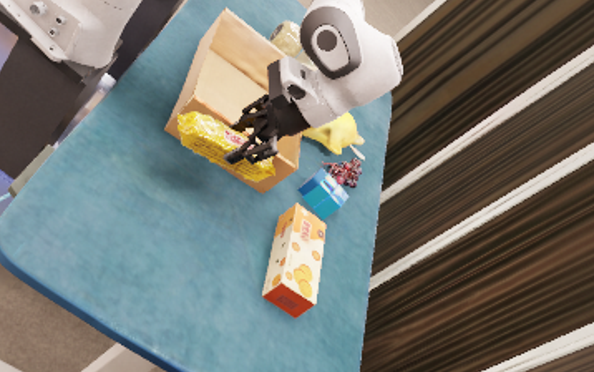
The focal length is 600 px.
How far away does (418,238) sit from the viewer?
1.950m

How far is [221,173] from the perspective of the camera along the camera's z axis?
1.245 m

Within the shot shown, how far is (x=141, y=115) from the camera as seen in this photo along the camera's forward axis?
46.48 inches

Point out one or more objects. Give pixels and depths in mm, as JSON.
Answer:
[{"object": "blue box", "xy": [326, 200], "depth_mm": 1370}, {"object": "yellow snack bag", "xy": [198, 137], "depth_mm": 1030}]

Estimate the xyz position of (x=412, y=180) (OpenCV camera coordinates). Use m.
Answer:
(0.442, -0.021, 2.299)

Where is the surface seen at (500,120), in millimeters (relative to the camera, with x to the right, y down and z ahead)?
(701, -225, 2078)

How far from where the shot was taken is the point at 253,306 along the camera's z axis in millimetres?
1095

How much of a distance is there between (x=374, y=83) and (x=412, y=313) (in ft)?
3.227

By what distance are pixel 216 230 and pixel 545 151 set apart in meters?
1.054

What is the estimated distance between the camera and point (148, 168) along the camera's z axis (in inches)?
43.80

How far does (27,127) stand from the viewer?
1.218 meters

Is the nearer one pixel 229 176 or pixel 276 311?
pixel 276 311

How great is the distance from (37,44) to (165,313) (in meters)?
0.534

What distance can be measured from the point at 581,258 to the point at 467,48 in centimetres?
99.2

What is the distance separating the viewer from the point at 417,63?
2256mm

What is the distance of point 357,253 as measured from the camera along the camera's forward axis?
141.8 cm

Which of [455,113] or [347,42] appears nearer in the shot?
[347,42]

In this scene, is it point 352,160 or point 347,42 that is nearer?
point 347,42
